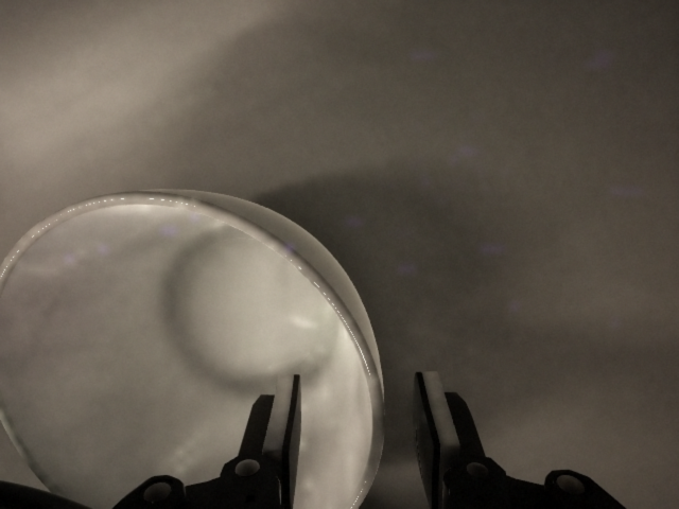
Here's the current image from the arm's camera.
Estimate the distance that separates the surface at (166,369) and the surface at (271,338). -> ~0.048 meters
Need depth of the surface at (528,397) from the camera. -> ~0.211 meters
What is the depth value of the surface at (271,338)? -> ~0.219 meters
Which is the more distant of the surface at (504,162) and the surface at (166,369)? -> the surface at (166,369)
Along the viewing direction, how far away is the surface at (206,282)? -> ~0.217 meters
